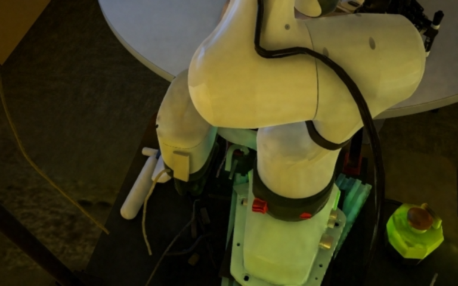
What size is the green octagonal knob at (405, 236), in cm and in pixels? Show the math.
Actual size ≈ 10.3 cm
Edge pixels: (389, 252), (434, 212)
Size in the image = √((434 - 389)² + (252 - 212)²) = 60 px
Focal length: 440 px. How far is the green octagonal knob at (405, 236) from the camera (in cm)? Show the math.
Depth = focal length × actual size / size in the image = 440 × 10.3 / 60 = 75.5 cm
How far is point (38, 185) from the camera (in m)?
1.752
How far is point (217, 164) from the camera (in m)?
0.857
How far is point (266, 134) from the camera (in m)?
0.568
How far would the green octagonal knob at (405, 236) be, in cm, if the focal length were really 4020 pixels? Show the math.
Depth = focal length × actual size / size in the image = 4020 × 10.3 / 60 = 690.1 cm
